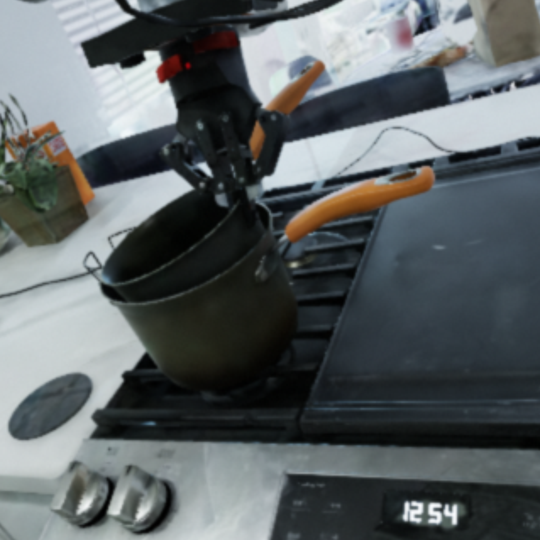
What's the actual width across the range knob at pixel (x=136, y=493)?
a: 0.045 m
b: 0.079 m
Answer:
a: 0.045 m
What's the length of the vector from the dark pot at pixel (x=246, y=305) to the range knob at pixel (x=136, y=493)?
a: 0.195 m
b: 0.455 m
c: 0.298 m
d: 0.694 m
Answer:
a: 0.195 m
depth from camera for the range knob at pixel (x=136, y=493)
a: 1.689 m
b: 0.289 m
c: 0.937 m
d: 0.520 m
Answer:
d: 0.520 m
